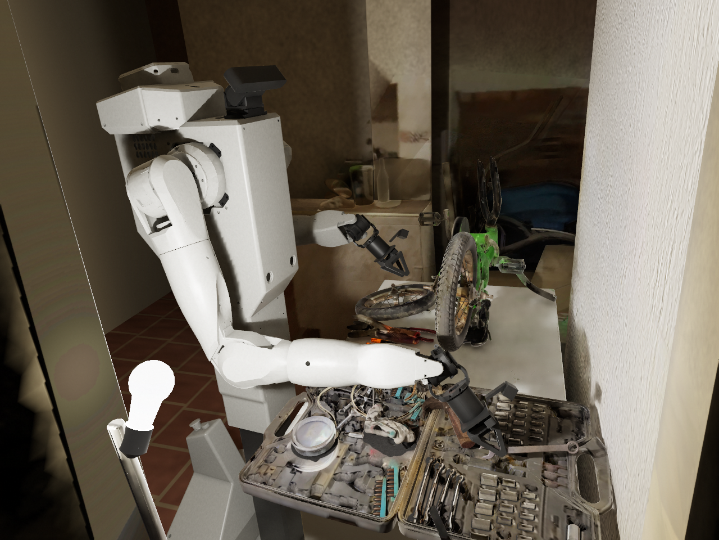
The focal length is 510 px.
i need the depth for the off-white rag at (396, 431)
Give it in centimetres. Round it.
Approximately 111 centimetres
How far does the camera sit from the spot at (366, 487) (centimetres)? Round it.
Approximately 103 centimetres
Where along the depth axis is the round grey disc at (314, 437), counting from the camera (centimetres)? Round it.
Approximately 115 centimetres
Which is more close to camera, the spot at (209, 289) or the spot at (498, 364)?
The spot at (209, 289)
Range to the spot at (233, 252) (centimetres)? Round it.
Approximately 126 centimetres
